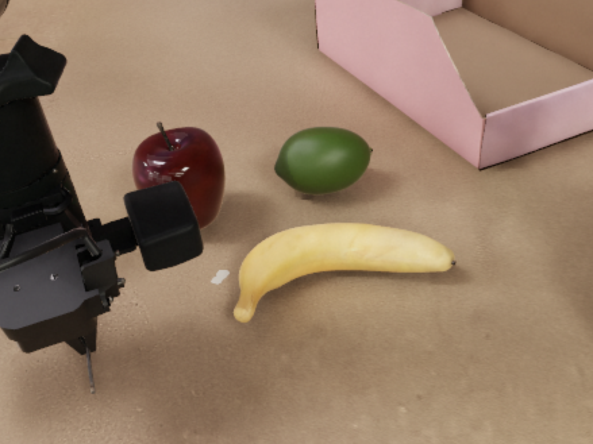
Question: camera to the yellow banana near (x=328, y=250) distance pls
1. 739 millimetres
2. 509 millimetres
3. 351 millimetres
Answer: 2

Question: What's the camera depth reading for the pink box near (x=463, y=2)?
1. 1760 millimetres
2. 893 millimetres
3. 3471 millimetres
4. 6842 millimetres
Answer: 2

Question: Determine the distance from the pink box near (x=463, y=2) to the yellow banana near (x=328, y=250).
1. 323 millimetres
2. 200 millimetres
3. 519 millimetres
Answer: 3

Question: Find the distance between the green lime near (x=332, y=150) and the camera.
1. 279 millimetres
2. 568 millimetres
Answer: 2

